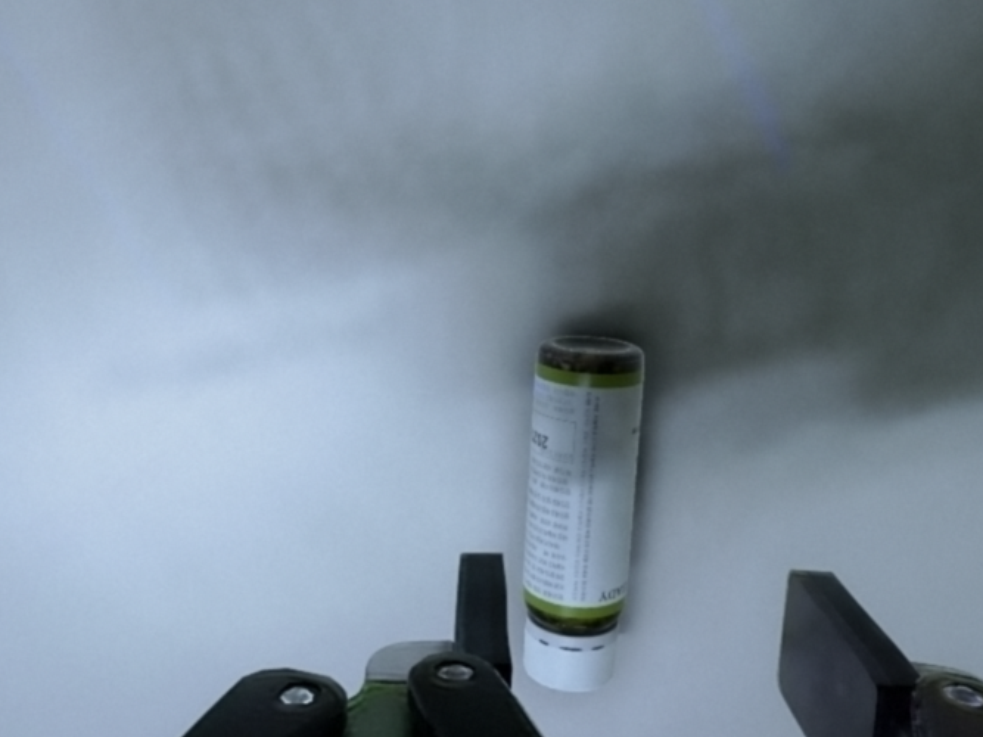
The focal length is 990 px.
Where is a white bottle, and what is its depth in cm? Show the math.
Pixel: (588, 553)
Edge pixels: (573, 651), (591, 337)
Span in pixels = √((591 - 573)² + (651 - 337)²) = 315 px
True span ≈ 7.0 cm
Depth = focal length × true span / span in pixels = 990 × 7.0 / 315 = 22.0 cm
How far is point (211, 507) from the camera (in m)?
0.239
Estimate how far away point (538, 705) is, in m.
0.249
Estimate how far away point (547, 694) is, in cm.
24.8
